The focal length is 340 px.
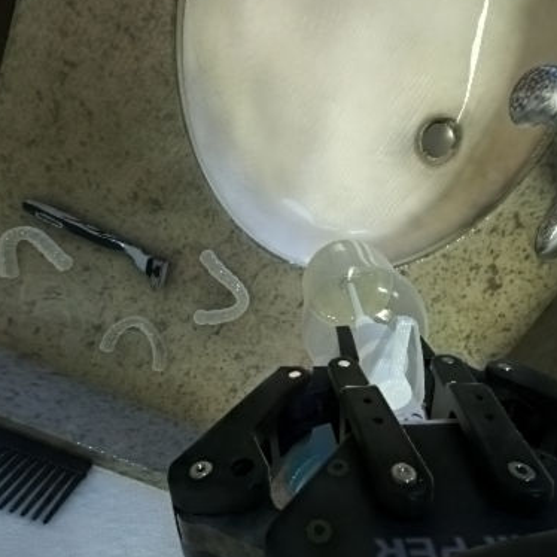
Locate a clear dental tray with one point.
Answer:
(206, 256)

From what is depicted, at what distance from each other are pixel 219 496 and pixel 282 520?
0.016 meters

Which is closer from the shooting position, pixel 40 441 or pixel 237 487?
pixel 237 487

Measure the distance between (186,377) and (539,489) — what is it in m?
0.365

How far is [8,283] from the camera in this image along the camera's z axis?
1.220 ft

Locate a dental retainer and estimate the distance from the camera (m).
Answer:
[157,338], 0.366 m

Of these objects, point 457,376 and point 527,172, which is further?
point 527,172

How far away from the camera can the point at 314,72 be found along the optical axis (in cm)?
42.4

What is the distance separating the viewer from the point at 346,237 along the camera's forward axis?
446 mm

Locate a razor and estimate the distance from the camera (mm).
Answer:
(48, 213), 337 mm

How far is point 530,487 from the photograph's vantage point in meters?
0.059

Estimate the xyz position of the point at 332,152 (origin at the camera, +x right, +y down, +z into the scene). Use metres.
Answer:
(0.073, -0.158, 0.447)

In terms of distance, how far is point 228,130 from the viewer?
39.8 centimetres

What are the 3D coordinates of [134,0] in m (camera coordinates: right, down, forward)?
(-0.110, -0.217, 0.308)

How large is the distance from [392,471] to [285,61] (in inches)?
17.74

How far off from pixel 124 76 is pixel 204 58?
87 millimetres

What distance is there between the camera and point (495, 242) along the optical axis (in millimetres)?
325

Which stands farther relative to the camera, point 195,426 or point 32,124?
point 195,426

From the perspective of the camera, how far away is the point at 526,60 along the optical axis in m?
0.381

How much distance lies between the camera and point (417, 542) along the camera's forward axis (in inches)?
2.28
